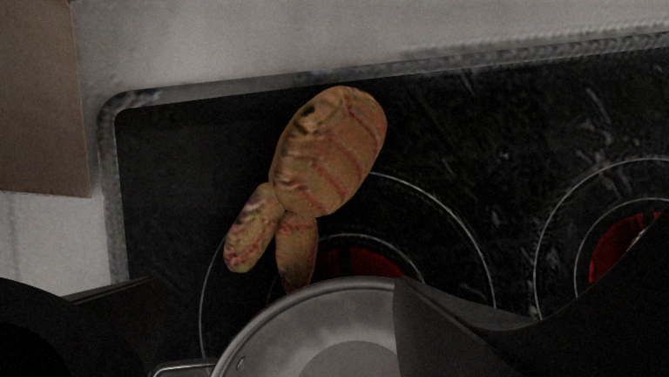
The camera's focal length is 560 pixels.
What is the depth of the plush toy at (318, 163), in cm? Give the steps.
Physical span ≈ 6.0 cm
Edges: (275, 245), (359, 89)
Span in pixels = √((359 − 275)² + (245 − 89)²) = 177 px
Depth = focal length × physical span ÷ span in pixels = 560 × 6.0 ÷ 177 = 19.0 cm
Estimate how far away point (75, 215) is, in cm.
20.3
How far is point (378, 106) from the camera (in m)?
0.190
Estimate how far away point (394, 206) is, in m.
0.203
